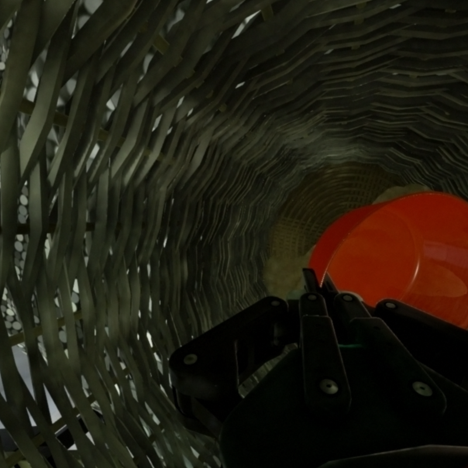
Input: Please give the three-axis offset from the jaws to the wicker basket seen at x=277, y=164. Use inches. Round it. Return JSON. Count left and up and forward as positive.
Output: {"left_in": 1, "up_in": 3, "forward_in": 2}
